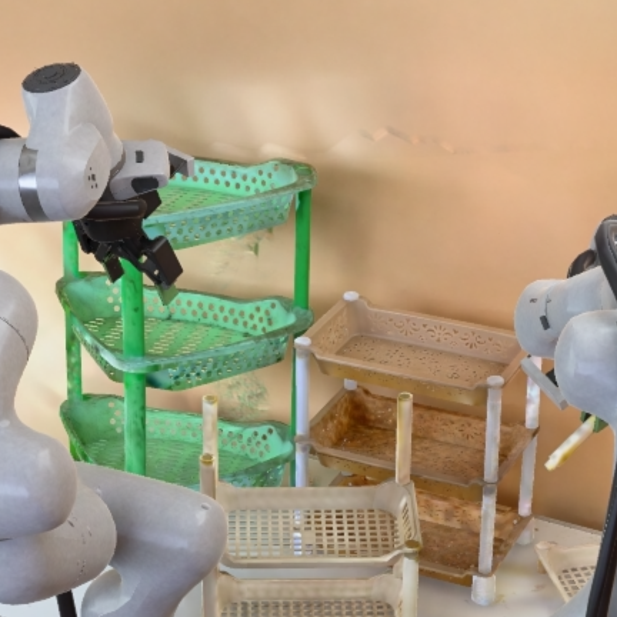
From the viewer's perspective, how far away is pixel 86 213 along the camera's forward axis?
89.40 inches

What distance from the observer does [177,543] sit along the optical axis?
227.3 cm

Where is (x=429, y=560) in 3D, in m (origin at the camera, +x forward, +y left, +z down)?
(2.889, -0.172, 0.358)

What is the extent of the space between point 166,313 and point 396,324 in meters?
0.370

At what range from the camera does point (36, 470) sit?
198.8cm

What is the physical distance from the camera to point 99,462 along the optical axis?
306.7 centimetres

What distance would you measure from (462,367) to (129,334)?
46.0 cm

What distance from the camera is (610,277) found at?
202.3cm

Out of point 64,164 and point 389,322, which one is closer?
point 64,164

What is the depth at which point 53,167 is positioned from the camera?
2221 millimetres

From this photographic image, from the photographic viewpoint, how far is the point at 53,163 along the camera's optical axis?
222.2cm

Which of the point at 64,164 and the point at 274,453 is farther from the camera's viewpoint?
the point at 274,453

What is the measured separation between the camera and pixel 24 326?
2.080 metres

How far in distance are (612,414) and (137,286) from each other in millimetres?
905

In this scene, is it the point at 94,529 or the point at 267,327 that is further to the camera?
the point at 267,327

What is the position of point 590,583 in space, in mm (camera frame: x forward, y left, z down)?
(2060, -285, 278)

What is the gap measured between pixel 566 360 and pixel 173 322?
1108 millimetres

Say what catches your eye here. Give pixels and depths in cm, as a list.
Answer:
- cream shelf rack [396,580]: 278.9 cm
- green corner rack [152,369]: 278.2 cm
